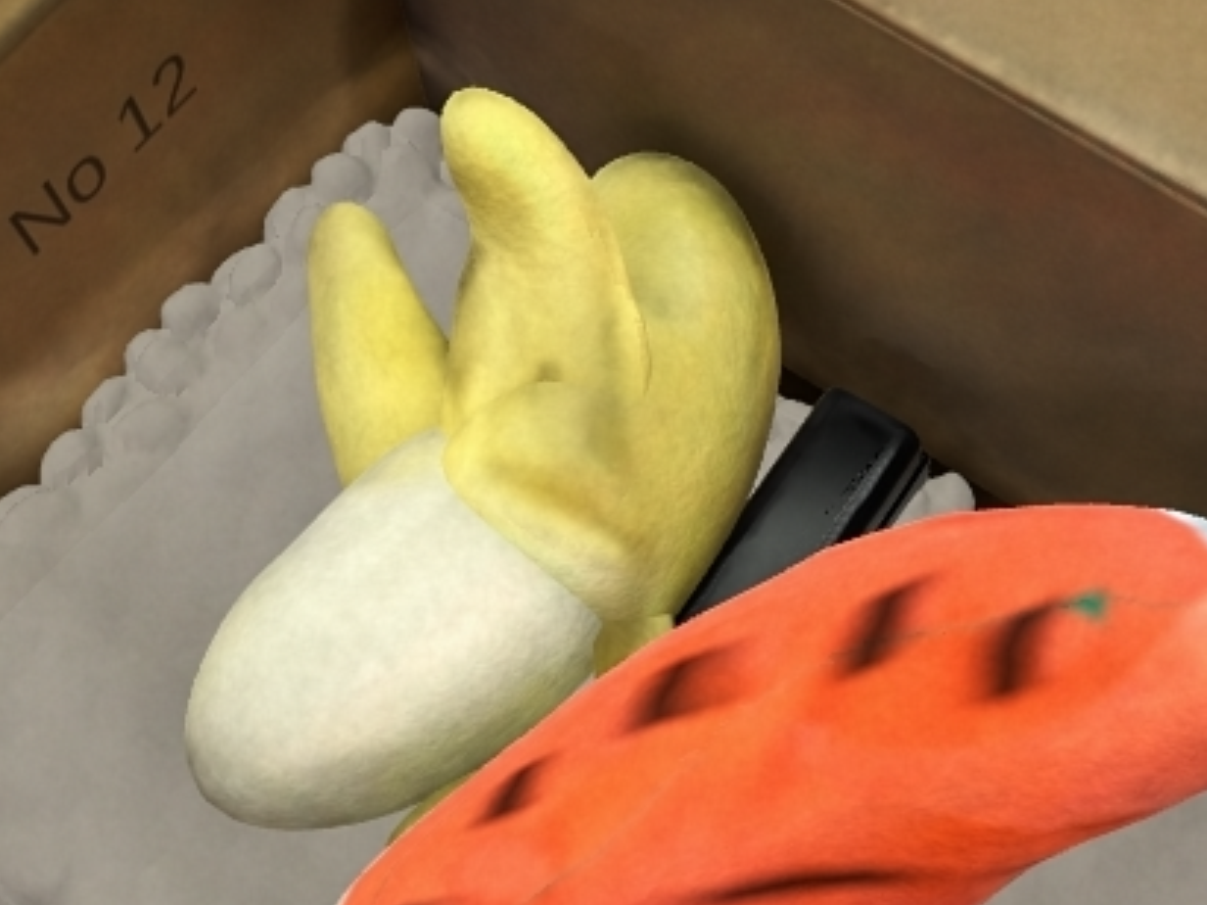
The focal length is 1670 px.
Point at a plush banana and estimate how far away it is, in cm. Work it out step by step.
Location: (609, 468)
Edge pixels: (332, 447), (720, 549)
Size in pixels = √((720 − 332)² + (549 − 447)²) = 401 px
True size ≈ 6.0 cm
Distance from the camera = focal length × true size / size in pixels = 1670 × 6.0 / 401 = 25.0 cm
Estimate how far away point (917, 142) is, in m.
0.229
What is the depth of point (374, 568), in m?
0.228
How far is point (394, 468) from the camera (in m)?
0.239
